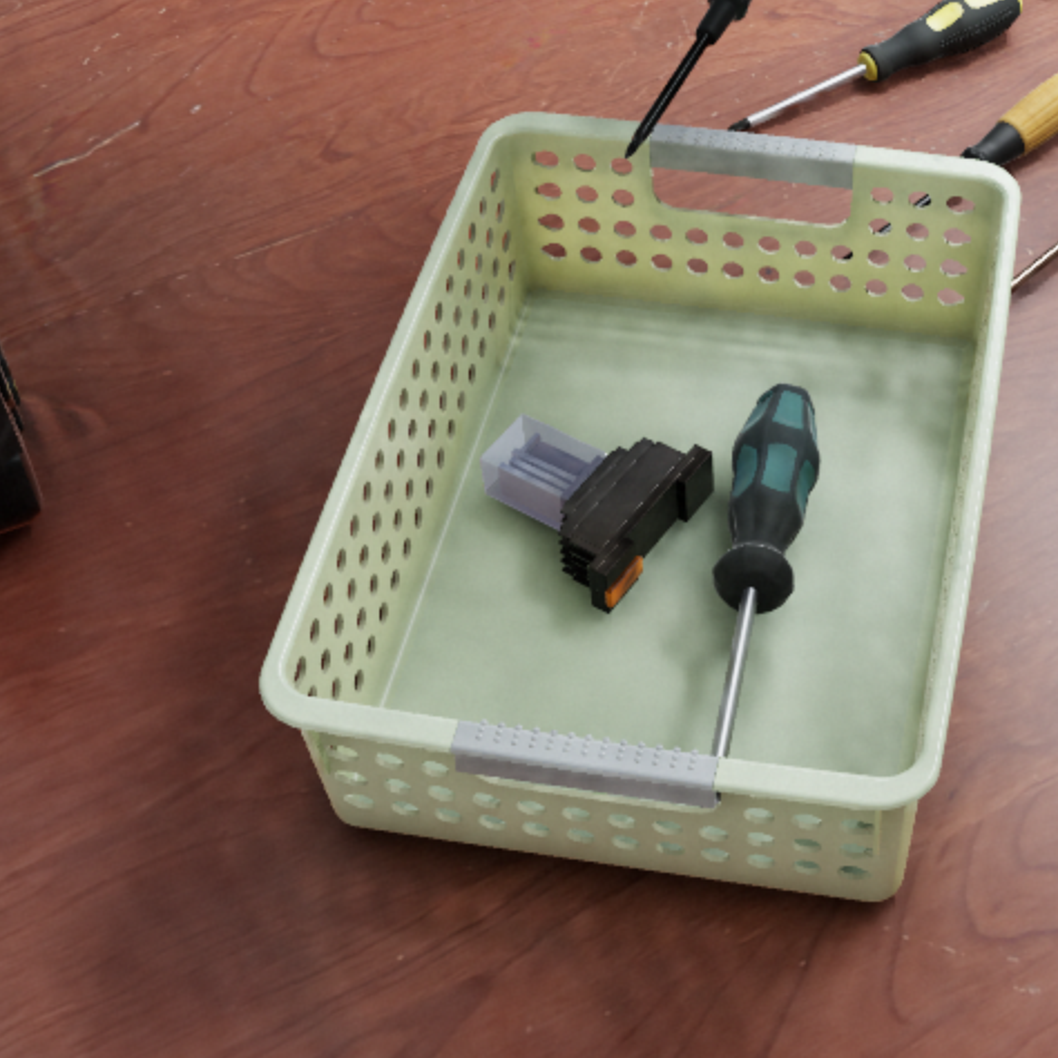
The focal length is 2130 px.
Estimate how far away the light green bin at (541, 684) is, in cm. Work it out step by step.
Actual size ≈ 21.4 cm
Edge pixels: (348, 446), (977, 539)
Size in pixels = √((977 − 348)² + (539 − 446)²) = 636 px
Depth = focal length × actual size ÷ size in pixels = 2130 × 21.4 ÷ 636 = 71.7 cm
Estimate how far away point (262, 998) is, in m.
0.68
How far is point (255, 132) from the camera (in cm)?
96.0
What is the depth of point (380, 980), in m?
0.68
